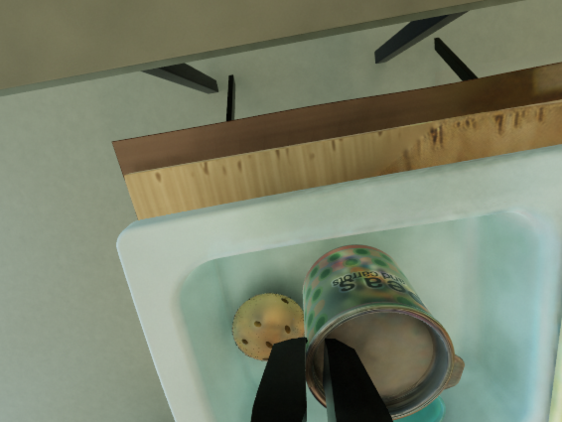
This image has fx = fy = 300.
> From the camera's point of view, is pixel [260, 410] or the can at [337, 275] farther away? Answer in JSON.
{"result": "can at [337, 275]"}
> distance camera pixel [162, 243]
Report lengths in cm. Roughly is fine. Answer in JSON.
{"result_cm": 16}
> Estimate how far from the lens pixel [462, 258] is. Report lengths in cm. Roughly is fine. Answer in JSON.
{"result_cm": 22}
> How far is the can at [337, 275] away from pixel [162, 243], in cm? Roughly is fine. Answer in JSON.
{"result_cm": 9}
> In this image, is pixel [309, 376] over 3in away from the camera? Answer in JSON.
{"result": true}
